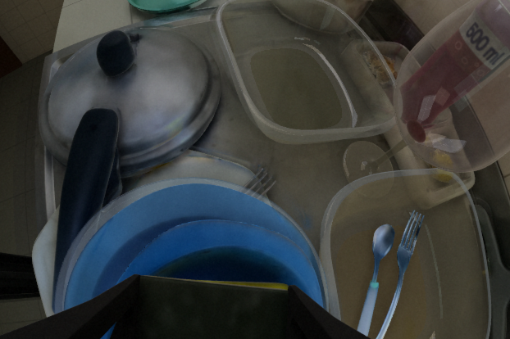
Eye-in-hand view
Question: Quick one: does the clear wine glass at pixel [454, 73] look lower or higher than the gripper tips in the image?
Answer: Higher.

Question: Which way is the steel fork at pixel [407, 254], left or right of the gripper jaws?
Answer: right

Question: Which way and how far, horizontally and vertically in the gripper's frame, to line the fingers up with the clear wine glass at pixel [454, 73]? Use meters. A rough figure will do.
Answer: 0.13 to the right, 0.11 up

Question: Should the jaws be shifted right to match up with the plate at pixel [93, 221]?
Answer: Nope.

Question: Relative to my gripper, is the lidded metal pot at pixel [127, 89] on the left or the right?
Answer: left

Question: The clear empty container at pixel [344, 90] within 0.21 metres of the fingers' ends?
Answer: Nope.

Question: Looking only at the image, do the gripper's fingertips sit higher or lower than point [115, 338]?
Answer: Higher.

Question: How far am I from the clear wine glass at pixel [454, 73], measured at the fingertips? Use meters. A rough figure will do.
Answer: 0.18

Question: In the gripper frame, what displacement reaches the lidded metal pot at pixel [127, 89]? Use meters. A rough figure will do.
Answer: 0.10 to the left, 0.09 up, 0.20 forward

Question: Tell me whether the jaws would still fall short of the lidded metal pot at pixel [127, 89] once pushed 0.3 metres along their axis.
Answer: Nope.

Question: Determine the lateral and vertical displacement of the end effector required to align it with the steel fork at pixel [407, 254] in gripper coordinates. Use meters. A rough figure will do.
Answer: 0.21 to the right, 0.08 down

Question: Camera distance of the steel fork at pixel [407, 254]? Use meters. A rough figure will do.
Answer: 0.25

